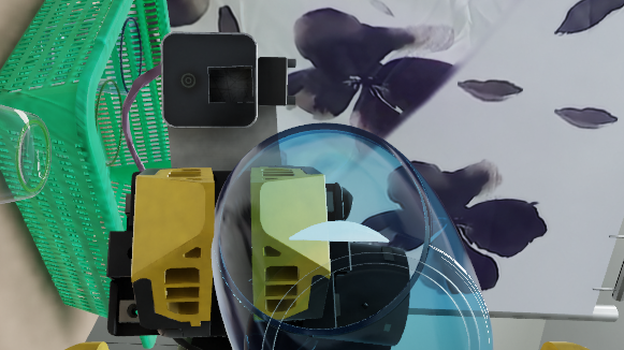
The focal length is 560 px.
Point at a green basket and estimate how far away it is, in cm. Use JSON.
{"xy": [63, 232], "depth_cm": 49.7}
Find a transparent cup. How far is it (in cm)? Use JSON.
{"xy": [353, 282], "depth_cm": 10.6}
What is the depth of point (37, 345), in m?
0.546
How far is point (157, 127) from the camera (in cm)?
71.2
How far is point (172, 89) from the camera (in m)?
0.239
